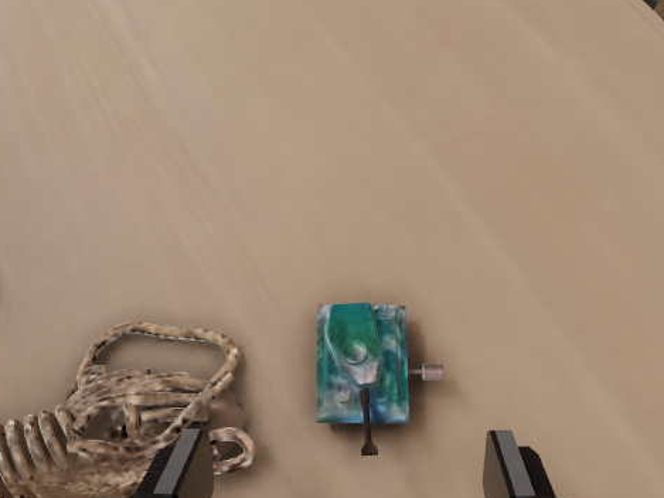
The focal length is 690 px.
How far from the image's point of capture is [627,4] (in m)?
0.359

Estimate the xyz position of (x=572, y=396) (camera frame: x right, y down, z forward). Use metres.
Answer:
(0.098, 0.059, 0.263)

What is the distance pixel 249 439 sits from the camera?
250 millimetres

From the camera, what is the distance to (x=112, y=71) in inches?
13.79

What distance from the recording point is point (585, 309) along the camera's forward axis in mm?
280

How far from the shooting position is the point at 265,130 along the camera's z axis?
0.326 meters

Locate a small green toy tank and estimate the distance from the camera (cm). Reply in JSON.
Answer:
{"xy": [375, 350], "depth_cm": 24.8}

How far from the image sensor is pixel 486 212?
0.302 meters

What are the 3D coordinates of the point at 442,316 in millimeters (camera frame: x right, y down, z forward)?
(46, 28, 281)

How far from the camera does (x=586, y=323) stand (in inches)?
10.90

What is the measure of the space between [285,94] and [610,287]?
0.589 feet

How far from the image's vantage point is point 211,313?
287 mm
